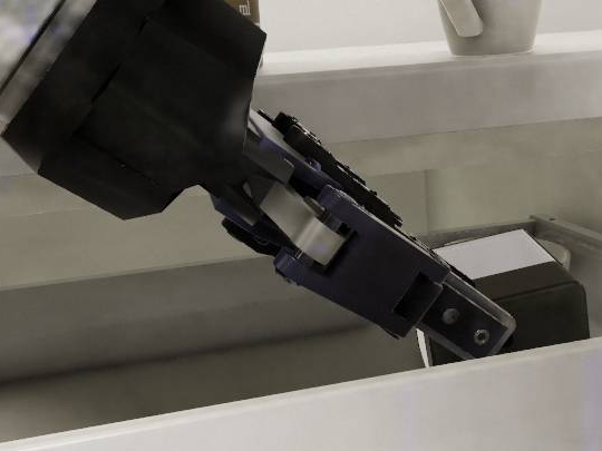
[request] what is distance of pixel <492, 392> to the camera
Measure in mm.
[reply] 205
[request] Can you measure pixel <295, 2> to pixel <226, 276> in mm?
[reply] 444
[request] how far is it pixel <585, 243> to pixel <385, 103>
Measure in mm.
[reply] 260
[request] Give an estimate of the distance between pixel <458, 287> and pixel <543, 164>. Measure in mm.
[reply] 463
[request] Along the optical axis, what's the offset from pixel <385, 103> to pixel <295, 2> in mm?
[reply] 555
